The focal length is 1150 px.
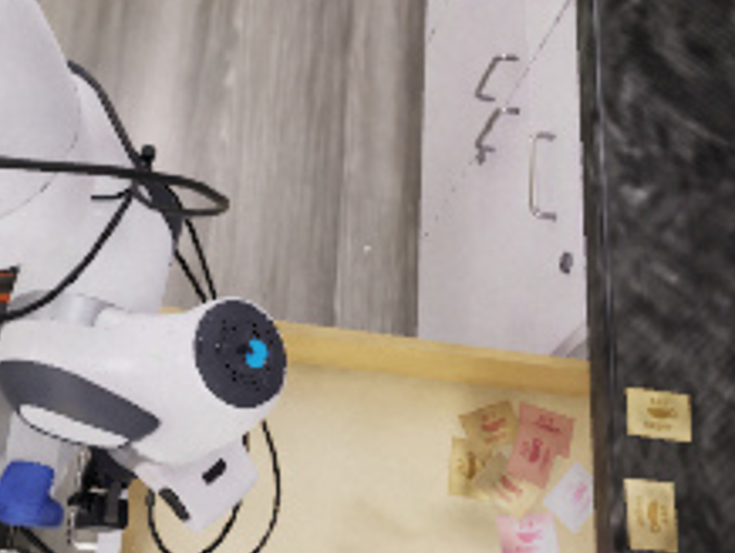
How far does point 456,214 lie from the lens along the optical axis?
5.642 ft

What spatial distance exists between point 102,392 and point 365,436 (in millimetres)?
494

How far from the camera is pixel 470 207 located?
5.406ft

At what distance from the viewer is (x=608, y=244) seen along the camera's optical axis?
1119 mm

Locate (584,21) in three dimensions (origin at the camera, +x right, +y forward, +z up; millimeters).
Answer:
(232, 1238, 274)

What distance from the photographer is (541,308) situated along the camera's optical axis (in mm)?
1290

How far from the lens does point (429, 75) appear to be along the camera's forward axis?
2.04m

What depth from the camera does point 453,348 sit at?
1124 mm

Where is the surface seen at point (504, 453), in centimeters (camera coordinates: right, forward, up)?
(13.7, 118.2, -17.8)

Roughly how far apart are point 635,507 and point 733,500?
0.307ft

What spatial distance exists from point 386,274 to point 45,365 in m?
1.36

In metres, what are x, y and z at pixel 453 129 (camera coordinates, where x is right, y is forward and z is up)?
(0.134, 1.806, 0.231)

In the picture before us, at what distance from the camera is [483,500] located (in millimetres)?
1158

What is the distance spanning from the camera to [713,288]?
1.12 meters

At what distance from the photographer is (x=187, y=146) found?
2.04m
